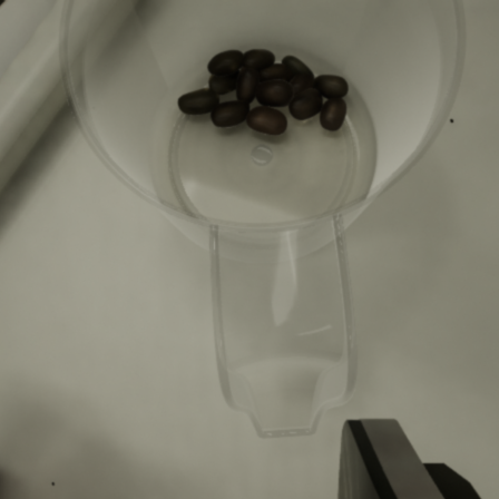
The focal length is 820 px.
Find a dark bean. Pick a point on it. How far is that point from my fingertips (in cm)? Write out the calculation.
Where the fingertips would meet: pixel (131, 460), depth ≈ 11.5 cm
Dark bean: pixel (275, 93), depth ≈ 24.1 cm
Forward = object depth - fingertip depth = 24.1 - 11.5 = 12.6 cm
Right of the fingertips ≈ 3.0 cm
Down from the fingertips ≈ -7.8 cm
Straight-line distance = √(forward² + right² + down²) = √(12.6² + 3.0² + (-7.8)²) = 15.1 cm
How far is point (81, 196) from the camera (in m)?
0.250
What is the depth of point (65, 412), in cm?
23.9
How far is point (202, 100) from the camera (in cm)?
24.5
